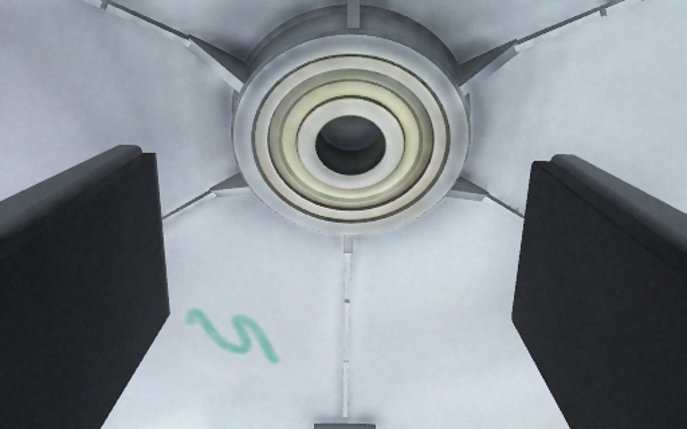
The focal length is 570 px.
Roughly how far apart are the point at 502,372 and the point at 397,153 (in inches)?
2.78

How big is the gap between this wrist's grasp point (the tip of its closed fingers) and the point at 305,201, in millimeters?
17

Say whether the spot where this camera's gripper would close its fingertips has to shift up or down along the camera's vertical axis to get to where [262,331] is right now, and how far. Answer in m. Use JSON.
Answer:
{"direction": "down", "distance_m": 0.024}

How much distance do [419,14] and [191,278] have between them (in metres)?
0.074

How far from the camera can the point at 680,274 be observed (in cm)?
4.9

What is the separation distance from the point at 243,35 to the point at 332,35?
1.7 centimetres

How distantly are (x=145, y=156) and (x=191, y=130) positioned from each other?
0.022m

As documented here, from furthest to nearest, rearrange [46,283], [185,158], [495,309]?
[495,309], [185,158], [46,283]

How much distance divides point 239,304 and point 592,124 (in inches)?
3.30

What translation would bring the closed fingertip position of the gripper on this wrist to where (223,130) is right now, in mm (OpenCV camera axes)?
(-23, -20, 13)

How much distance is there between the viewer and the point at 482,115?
0.103m

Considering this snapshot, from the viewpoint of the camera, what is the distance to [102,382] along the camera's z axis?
0.070 metres

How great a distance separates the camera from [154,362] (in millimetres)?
138

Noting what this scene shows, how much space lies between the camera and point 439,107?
9.4cm

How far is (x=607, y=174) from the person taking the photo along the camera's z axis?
7.6 cm

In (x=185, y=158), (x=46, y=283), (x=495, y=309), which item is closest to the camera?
(x=46, y=283)

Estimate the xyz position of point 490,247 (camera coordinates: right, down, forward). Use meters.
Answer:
(0.031, 0.007, 0.121)

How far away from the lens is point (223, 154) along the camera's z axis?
10.9 cm

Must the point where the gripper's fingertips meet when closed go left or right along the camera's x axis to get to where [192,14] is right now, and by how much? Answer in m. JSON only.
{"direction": "left", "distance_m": 0.025}

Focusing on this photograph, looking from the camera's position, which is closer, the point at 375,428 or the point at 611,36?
the point at 611,36

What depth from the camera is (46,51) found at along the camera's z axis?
9.3 cm

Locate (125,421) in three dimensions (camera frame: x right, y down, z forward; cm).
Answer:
(-5.4, 5.1, 14.0)

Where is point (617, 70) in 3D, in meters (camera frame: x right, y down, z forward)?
(0.046, -0.024, 0.095)

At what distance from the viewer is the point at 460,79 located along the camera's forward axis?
93 mm

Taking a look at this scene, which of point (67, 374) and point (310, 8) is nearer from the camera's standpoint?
point (67, 374)

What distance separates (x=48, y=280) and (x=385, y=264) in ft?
0.262

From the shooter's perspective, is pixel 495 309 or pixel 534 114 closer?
pixel 534 114
